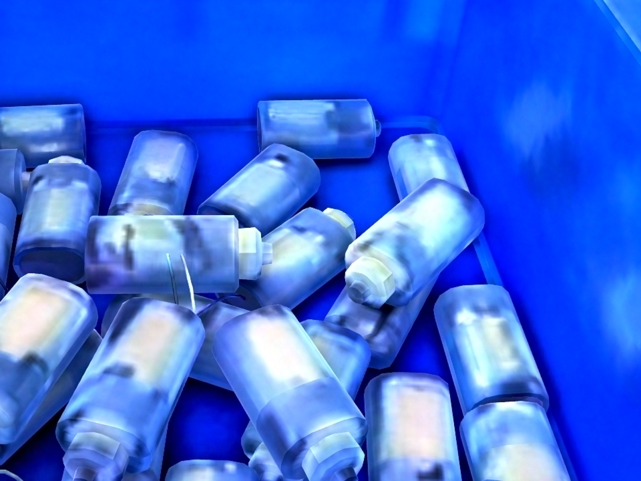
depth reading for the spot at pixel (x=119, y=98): 21.6 centimetres
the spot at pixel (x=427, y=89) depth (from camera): 22.5 centimetres
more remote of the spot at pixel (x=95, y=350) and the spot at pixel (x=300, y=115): The spot at pixel (x=300, y=115)
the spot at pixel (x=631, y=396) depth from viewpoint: 13.5 centimetres
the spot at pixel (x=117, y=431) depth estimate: 13.1 centimetres
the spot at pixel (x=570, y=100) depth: 15.5 centimetres
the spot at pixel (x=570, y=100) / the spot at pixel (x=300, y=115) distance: 7.3 centimetres
